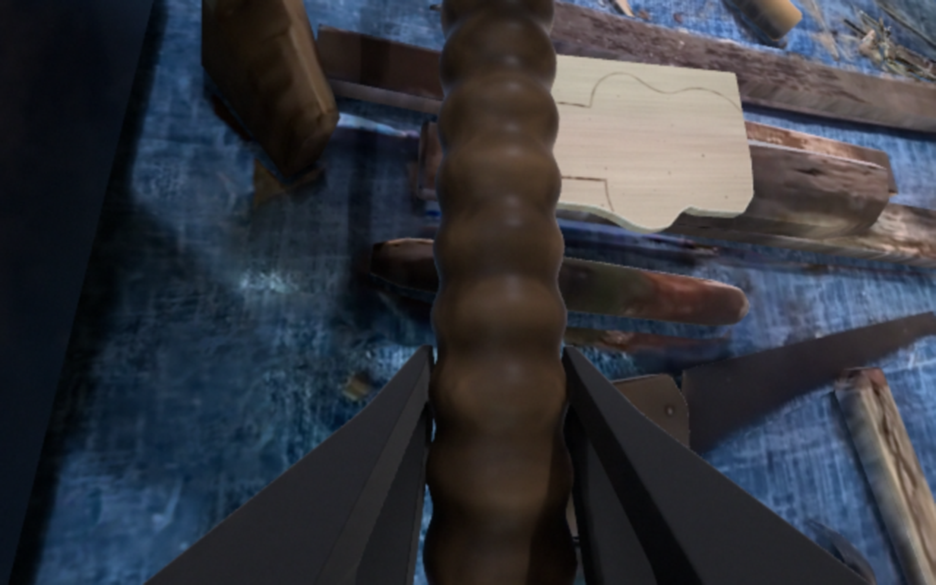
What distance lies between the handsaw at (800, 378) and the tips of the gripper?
399 mm
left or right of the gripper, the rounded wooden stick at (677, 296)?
right
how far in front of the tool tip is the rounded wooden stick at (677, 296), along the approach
187 mm
